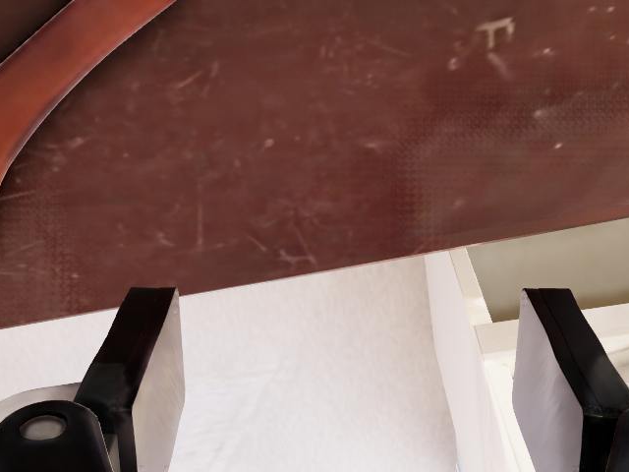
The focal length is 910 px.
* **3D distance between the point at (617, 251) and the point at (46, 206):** 38.1 in
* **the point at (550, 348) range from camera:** 4.8 in
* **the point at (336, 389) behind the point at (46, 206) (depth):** 41.0 in
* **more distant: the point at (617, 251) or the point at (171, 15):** the point at (617, 251)
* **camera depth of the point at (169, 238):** 12.9 in
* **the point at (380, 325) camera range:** 51.5 in
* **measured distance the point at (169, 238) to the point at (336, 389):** 41.8 in
